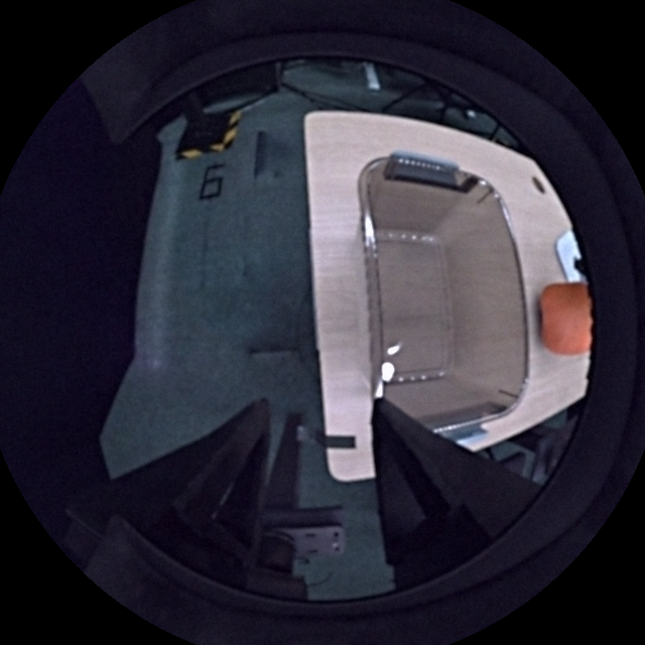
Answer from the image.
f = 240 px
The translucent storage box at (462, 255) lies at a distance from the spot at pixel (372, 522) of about 116.6 centimetres.
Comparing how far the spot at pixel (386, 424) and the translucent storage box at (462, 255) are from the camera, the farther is the translucent storage box at (462, 255).
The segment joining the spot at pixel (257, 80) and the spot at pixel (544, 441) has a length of 183.6 centimetres.
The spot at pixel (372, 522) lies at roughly 82.2 centimetres from the camera.
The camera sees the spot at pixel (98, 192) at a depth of 50.4 centimetres.
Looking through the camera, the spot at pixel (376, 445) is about 8.2 centimetres away.
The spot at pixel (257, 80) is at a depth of 78.7 centimetres.
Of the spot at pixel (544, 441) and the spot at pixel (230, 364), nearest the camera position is the spot at pixel (544, 441).
